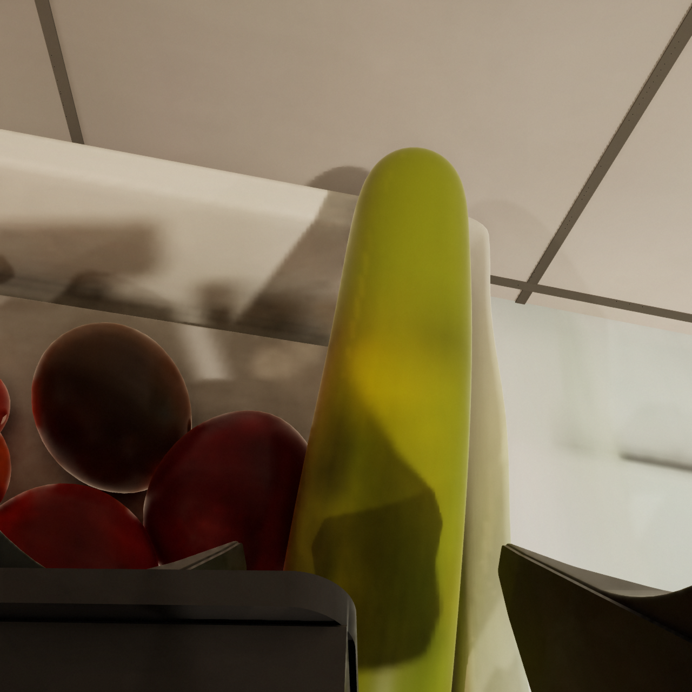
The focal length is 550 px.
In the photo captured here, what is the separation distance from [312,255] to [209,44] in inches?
5.31

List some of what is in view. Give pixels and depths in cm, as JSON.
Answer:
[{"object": "tomato", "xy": [119, 413], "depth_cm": 25.1}, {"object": "green cucumber", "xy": [370, 469], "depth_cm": 19.0}]

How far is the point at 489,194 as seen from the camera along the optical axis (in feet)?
1.233

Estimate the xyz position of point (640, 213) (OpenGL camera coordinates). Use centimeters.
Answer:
(20.0, 9.0, -37.4)

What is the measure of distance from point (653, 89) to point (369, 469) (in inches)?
10.82

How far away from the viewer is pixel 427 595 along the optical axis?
0.588 ft

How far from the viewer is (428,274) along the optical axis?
22.8 centimetres

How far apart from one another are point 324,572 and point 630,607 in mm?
114

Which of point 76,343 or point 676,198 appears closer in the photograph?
point 76,343

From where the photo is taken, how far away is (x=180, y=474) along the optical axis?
231mm

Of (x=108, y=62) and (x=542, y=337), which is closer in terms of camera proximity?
(x=108, y=62)

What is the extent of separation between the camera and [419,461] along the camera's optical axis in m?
0.192

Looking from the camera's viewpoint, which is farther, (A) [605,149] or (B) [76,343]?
(A) [605,149]

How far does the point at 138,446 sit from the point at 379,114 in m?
0.239

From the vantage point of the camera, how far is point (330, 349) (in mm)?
231

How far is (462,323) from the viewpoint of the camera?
22.8 cm

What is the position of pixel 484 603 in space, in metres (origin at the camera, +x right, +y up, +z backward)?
(0.050, -0.093, -0.199)

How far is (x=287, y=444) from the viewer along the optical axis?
0.244m
